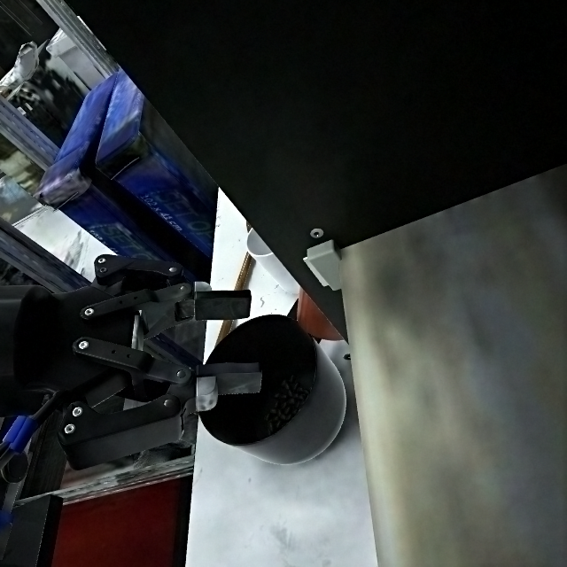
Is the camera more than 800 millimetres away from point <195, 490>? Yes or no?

no

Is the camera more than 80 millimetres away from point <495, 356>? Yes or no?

yes

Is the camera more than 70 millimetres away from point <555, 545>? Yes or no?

yes

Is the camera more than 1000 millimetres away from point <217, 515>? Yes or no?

no

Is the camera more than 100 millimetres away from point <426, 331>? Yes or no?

yes

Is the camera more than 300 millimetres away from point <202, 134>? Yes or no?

no

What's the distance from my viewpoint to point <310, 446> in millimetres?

~403 millimetres

